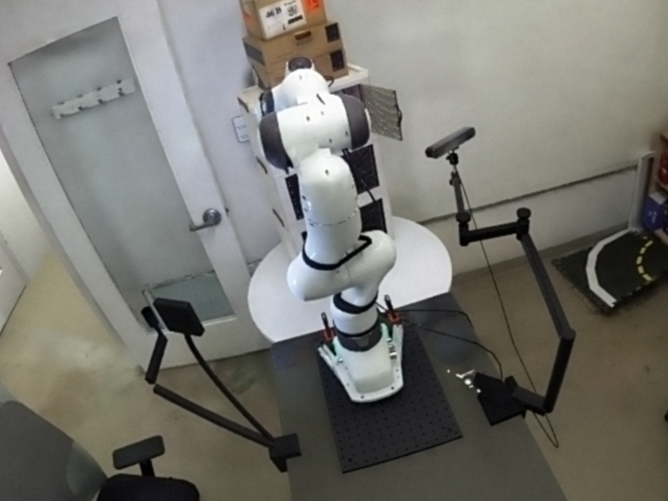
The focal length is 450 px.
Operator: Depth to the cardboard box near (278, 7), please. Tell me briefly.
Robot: 1.43 metres or so.
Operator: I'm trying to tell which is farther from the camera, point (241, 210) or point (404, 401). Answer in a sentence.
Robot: Point (241, 210), it's more distant.
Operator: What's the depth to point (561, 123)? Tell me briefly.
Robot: 2.19 metres from the camera.
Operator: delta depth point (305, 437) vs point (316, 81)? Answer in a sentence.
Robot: Point (305, 437) is farther by 0.28 metres.
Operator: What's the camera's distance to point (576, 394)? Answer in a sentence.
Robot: Point (576, 394) sits about 2.01 metres away.
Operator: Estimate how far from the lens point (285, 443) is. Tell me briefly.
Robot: Depth: 1.09 metres.
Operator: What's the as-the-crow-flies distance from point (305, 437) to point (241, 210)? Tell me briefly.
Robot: About 1.40 metres.
